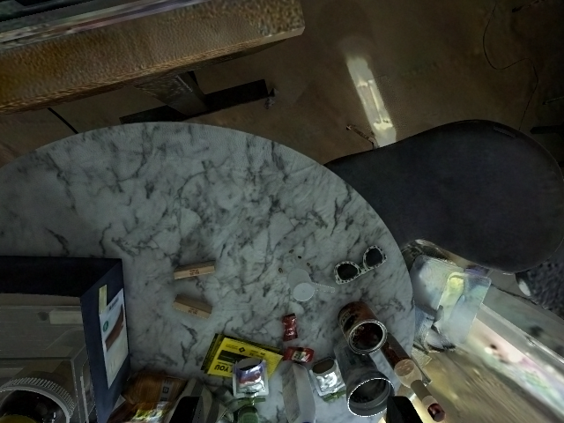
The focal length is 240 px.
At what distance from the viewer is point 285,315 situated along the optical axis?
1.693 feet

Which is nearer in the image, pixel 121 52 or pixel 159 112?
pixel 121 52

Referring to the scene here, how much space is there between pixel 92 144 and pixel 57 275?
0.214m

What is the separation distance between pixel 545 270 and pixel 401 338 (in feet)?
2.862

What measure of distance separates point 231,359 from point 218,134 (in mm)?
478

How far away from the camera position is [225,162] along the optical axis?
42.3 centimetres

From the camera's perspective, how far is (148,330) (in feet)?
1.606

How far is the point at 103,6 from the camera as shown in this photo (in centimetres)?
33.7

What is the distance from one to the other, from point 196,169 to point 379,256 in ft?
1.327

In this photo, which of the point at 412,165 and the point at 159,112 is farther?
the point at 159,112

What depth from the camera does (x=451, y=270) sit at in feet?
3.943

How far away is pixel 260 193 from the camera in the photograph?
0.445 metres

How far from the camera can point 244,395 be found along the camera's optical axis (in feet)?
1.817

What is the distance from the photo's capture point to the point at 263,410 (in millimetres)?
586

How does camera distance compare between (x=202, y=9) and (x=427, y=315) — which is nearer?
(x=202, y=9)

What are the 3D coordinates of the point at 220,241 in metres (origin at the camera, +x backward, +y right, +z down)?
(-0.459, -0.119, 0.057)

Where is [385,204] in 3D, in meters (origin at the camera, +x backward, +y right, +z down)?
(-0.816, 0.358, -0.026)
